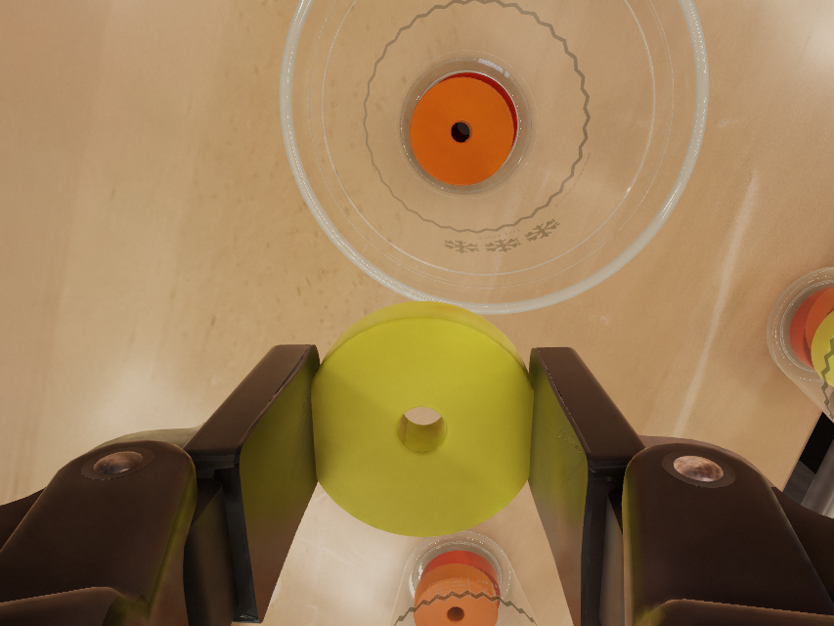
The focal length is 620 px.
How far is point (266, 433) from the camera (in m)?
0.070
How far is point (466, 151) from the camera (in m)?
0.219
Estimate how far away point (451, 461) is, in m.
0.095
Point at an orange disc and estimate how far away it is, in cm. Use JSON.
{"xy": [438, 155], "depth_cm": 21.9}
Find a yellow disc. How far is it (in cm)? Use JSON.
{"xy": [479, 455], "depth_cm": 9.5}
